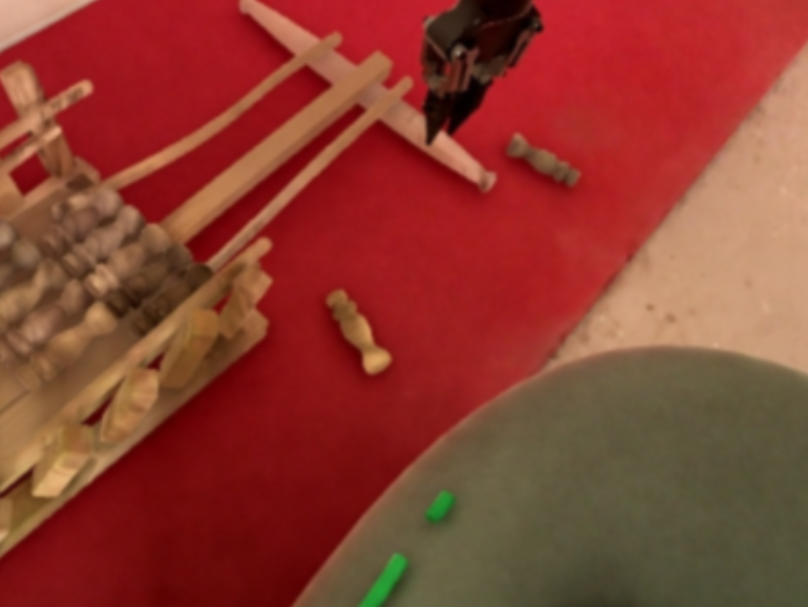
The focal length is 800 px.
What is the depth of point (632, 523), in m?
0.365
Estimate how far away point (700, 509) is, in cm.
37.5
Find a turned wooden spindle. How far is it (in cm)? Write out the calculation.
Position in the image: (544, 165)
Opposite edges: (510, 142), (576, 178)
Size in pixels = √((576 - 510)² + (178 - 142)²) = 75 px
Physical size ≈ 7.2 cm
Depth = focal length · physical size / size in pixels = 800 · 7.2 / 75 = 76.8 cm
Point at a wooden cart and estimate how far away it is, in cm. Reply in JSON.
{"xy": [17, 425], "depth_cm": 53.6}
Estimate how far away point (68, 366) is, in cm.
56.1
